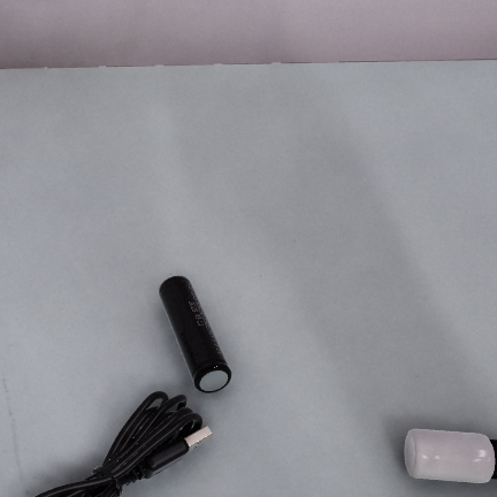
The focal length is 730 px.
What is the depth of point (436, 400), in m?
0.340
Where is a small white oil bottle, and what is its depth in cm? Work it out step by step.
Position in the image: (460, 464)
Opposite edges: (447, 480), (451, 431)
Span in the image = sqrt((451 - 447)^2 + (480 - 431)^2) = 49 px
Real span: about 2.0 cm
Depth = focal length * real span / span in the image = 730 * 2.0 / 49 = 29.8 cm
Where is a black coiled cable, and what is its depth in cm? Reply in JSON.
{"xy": [147, 456], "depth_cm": 29.5}
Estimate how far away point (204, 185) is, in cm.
48.1
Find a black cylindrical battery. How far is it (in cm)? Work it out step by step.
Position in the image: (188, 305)
Opposite edges: (177, 341), (211, 326)
Span in the image = sqrt((211 - 177)^2 + (341 - 326)^2) = 37 px
Real span: about 1.8 cm
Depth = focal length * real span / span in the image = 730 * 1.8 / 37 = 35.5 cm
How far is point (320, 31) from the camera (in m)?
0.645
